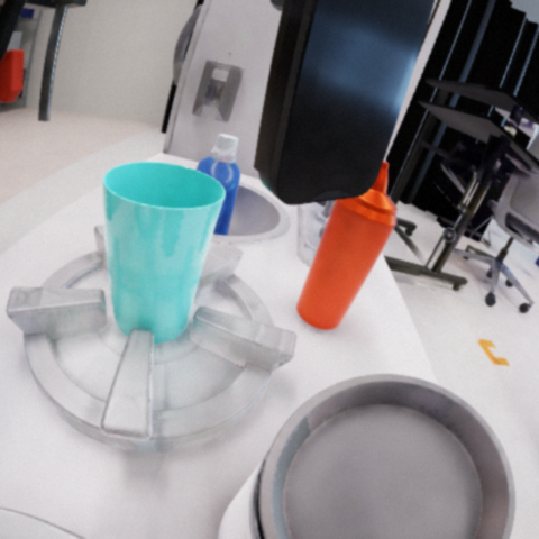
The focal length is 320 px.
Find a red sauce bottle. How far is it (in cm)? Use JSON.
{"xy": [332, 285], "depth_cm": 17.6}
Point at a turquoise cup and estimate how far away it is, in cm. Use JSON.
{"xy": [163, 216], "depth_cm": 9.1}
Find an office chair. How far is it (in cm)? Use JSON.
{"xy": [538, 220], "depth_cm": 128.6}
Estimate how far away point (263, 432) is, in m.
0.123
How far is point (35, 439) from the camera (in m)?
0.076
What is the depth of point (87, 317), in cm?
11.5
